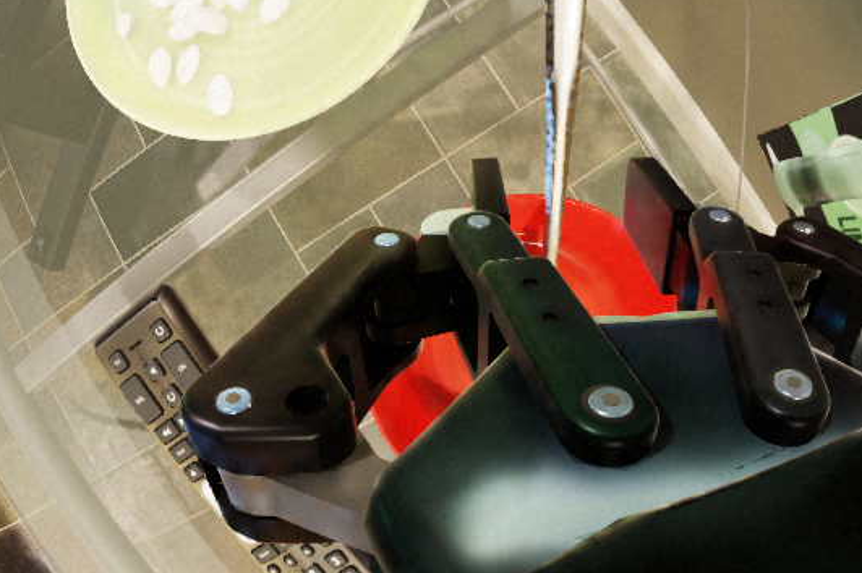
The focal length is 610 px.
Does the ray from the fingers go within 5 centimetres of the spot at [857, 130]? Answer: No.
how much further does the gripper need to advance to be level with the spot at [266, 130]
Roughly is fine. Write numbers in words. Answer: Eight centimetres.
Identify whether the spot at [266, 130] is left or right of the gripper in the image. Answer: Left.
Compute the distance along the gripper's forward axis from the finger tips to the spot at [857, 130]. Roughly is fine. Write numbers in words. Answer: Three centimetres.
